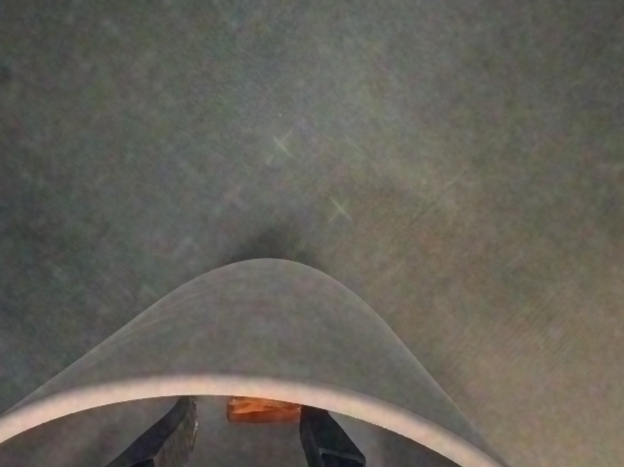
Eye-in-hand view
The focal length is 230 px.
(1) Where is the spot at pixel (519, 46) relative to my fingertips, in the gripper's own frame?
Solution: right: 14.3 centimetres, up: 16.7 centimetres and forward: 4.9 centimetres
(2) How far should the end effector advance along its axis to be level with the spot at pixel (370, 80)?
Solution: 5.1 centimetres
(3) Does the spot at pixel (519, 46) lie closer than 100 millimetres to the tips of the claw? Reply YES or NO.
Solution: NO
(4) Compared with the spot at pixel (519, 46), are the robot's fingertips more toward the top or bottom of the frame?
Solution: bottom
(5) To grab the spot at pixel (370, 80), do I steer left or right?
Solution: right
